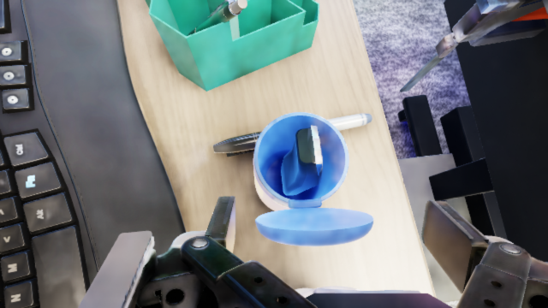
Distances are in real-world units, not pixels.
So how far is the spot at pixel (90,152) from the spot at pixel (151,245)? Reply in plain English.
About 18.5 centimetres apart.
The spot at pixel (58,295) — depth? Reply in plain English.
Roughly 22.7 centimetres.
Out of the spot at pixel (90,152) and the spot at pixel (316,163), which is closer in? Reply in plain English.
the spot at pixel (316,163)
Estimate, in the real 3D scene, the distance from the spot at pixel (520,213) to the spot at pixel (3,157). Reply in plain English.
About 57.4 centimetres.
